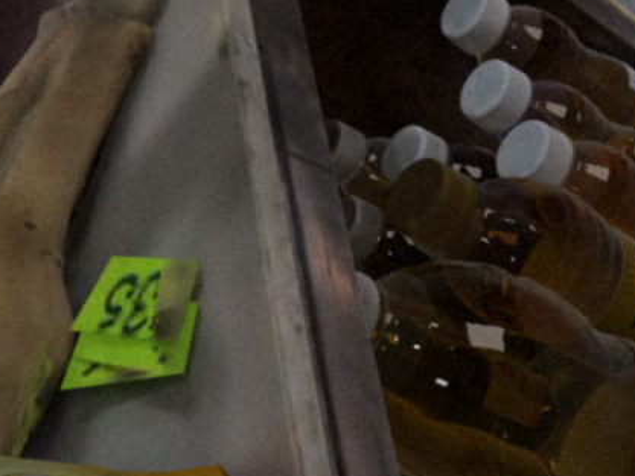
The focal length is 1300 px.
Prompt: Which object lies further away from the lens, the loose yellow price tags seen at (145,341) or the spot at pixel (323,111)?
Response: the spot at pixel (323,111)

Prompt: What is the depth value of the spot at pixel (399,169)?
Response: 614 mm

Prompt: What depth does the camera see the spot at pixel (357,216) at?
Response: 627 mm

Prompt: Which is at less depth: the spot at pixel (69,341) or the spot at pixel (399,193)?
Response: the spot at pixel (69,341)

